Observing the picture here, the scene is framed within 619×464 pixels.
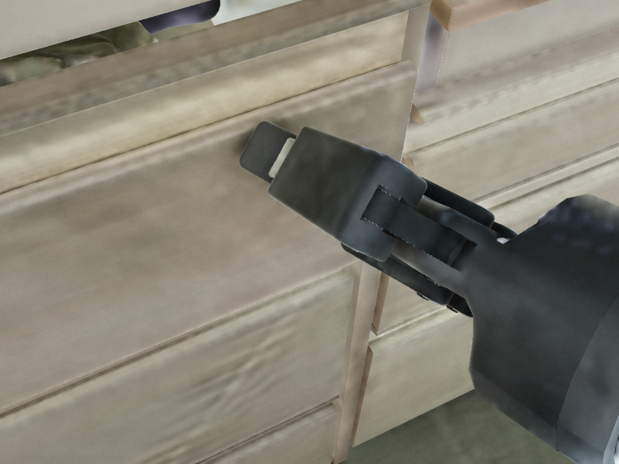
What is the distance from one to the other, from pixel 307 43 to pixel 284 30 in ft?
0.086

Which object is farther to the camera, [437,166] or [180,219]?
[437,166]

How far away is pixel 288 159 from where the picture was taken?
0.235m

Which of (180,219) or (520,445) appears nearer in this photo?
(180,219)

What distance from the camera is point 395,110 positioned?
322 millimetres

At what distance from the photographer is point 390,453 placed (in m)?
0.891

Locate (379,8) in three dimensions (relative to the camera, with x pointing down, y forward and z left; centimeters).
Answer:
(-8.6, 26.8, -2.7)

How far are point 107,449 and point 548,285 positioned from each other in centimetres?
44.0

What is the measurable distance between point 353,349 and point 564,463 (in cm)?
44.4

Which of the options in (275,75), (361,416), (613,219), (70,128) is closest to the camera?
(613,219)

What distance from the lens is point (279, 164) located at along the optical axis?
0.841 feet

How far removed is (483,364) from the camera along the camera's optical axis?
20.3cm

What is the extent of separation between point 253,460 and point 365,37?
538mm

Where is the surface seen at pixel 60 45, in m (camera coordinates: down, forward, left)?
(-0.093, 0.349, 0.124)

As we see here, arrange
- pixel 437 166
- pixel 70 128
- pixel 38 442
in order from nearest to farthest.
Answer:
1. pixel 70 128
2. pixel 437 166
3. pixel 38 442

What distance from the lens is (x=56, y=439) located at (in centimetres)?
48.7

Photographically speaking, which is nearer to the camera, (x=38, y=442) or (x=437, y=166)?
(x=437, y=166)

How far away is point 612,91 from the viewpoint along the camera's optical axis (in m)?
0.447

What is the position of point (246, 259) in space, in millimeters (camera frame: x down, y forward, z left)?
(14, 363, 33)

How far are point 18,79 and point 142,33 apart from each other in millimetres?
99

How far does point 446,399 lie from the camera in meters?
0.856

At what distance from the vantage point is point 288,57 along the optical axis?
11.23 inches

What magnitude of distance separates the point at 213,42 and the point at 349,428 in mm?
615
